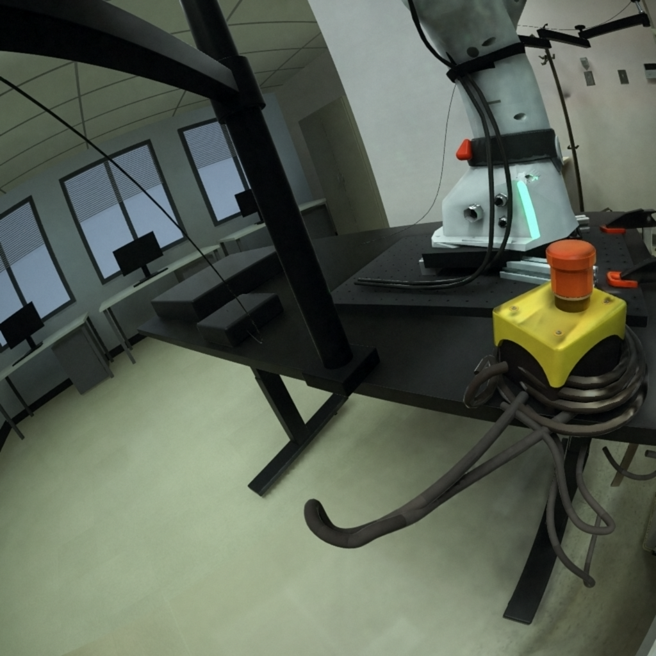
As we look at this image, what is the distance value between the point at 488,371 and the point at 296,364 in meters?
0.246

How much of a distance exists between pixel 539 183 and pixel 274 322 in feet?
1.478

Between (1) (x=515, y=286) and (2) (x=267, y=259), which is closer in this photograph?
(1) (x=515, y=286)

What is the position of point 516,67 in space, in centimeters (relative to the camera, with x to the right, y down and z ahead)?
(22.0, -30.3, 26.1)

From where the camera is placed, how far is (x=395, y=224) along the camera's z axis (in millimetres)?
1215

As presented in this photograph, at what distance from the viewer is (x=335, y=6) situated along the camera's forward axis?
784 millimetres

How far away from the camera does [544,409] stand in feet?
0.703

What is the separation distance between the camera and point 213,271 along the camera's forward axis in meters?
0.907

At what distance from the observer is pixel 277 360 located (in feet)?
1.428

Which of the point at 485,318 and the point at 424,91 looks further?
the point at 424,91

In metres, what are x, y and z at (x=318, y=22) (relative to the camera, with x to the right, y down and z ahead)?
(-0.035, -1.136, 0.875)

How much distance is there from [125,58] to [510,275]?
432 mm

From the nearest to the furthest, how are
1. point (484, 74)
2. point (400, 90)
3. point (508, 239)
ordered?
point (484, 74)
point (508, 239)
point (400, 90)

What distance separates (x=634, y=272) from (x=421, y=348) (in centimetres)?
27.3

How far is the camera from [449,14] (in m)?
0.223

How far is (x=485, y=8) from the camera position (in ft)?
0.686

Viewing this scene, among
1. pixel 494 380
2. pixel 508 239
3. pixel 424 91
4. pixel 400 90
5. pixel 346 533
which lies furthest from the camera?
pixel 400 90

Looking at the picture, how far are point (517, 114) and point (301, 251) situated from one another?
1.021 ft

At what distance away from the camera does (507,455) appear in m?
0.192

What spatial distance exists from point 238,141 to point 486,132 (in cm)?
26.7

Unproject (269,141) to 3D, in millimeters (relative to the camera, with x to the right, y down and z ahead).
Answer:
(-49, -154, 244)

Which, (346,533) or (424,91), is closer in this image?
(346,533)

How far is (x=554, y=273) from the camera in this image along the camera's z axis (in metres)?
0.201
